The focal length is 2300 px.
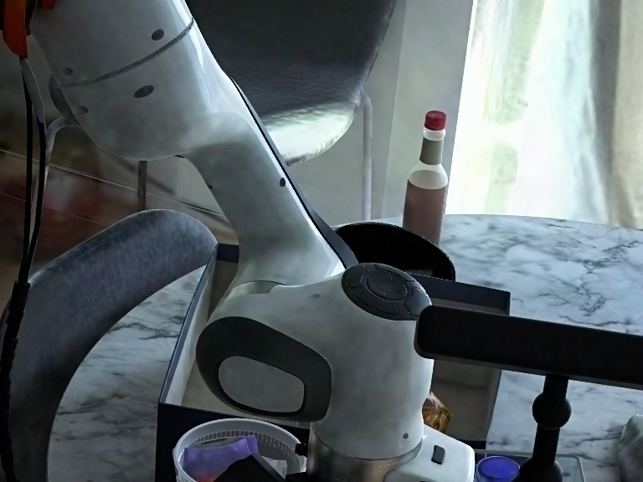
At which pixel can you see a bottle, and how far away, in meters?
(418, 209), 2.576 meters

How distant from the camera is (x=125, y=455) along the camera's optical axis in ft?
7.33

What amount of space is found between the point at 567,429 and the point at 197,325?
0.39 meters

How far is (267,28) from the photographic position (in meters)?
3.72

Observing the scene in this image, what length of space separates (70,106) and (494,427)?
803 millimetres

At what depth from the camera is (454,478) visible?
1.77m

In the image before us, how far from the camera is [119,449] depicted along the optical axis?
7.354ft

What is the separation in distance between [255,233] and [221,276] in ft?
1.76

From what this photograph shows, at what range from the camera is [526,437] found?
2322mm

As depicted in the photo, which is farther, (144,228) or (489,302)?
(144,228)

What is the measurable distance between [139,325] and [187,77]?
32.35 inches

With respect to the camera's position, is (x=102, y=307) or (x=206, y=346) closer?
(x=206, y=346)

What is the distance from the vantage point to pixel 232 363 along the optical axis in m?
1.73

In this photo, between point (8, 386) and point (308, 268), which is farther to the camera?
point (308, 268)

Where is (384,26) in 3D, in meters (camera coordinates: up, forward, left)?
(0.341, 3.655, -0.100)

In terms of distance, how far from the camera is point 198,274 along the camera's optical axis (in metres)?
2.54

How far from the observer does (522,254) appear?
8.672 feet

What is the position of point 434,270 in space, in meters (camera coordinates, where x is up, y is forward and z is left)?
(-0.033, 2.529, -0.125)
